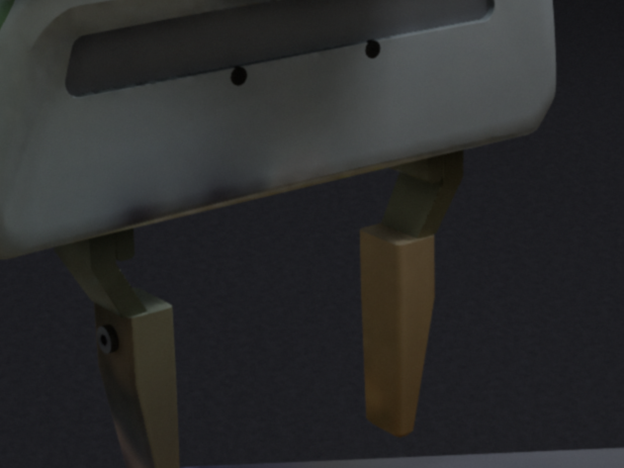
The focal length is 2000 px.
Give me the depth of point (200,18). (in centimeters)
I'd estimate 53.2 centimetres.
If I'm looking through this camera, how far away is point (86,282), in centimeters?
About 55.3 centimetres from the camera.
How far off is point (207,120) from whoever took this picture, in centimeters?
About 53.9 centimetres.
